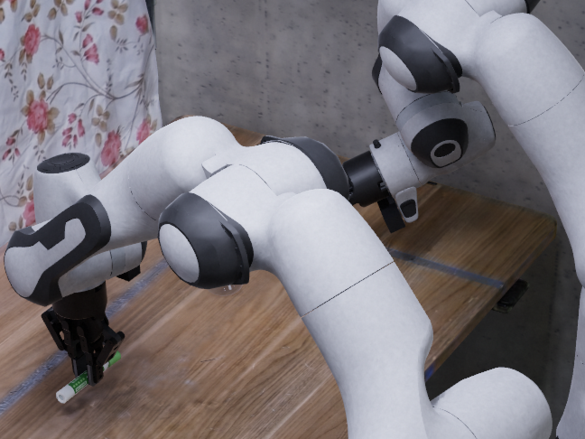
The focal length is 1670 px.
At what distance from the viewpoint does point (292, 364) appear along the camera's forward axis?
239.4 cm

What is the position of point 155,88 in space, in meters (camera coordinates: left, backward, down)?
(0.244, -2.982, -0.233)

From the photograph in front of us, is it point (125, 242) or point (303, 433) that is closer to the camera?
point (125, 242)

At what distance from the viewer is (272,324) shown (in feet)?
8.13

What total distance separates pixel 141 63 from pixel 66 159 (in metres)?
0.79

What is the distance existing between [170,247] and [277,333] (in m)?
0.78

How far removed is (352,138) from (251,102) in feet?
0.68

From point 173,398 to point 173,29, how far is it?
0.89 metres

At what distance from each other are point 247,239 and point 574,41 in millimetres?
1041

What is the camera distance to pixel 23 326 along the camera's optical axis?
2.49m

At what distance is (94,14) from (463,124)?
719 mm

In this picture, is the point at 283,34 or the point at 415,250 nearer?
the point at 415,250

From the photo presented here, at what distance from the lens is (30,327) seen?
8.163 ft

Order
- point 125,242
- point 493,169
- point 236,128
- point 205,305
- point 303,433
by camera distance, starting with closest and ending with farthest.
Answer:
1. point 125,242
2. point 303,433
3. point 205,305
4. point 493,169
5. point 236,128

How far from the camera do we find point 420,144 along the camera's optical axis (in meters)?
2.38

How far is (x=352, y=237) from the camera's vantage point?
164.4cm

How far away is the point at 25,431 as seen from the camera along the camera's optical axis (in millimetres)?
2278

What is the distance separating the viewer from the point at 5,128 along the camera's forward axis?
2631 mm

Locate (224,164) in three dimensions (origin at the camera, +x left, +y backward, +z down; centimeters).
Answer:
(7.2, -176.7, -5.8)

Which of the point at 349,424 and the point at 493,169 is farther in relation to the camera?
the point at 493,169

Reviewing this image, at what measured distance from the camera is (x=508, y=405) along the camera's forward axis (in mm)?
1663

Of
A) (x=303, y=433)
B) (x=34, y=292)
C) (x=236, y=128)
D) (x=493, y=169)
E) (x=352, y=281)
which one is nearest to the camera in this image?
(x=352, y=281)

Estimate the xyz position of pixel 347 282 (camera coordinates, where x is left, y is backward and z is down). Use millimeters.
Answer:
(-53, -1630, 61)
